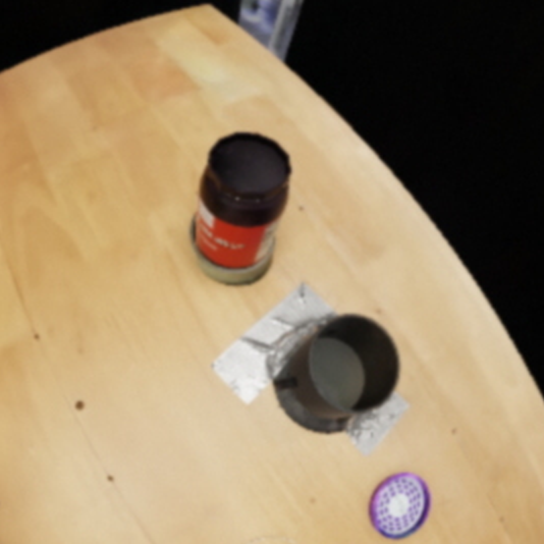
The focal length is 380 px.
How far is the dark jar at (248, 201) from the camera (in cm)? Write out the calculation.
Real size ≈ 6.7 cm
Edge pixels: (197, 197), (287, 204)
Apparent size = √((287 - 197)² + (204 - 197)²) = 90 px
Depth = focal length · real size / apparent size = 380 · 6.7 / 90 = 28.3 cm
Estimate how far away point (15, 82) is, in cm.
42.5
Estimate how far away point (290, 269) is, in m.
0.38
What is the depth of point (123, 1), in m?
0.48
